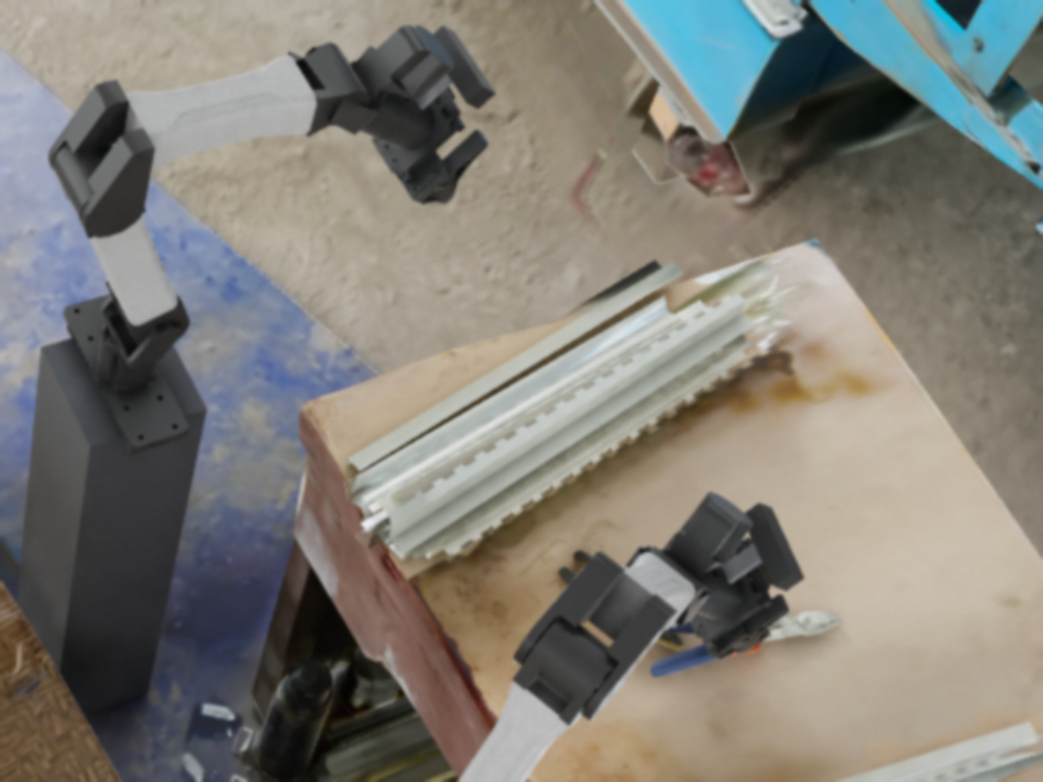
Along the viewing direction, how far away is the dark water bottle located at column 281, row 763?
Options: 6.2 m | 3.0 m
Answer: 3.0 m
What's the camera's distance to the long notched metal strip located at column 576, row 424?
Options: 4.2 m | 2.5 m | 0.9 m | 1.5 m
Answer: 2.5 m
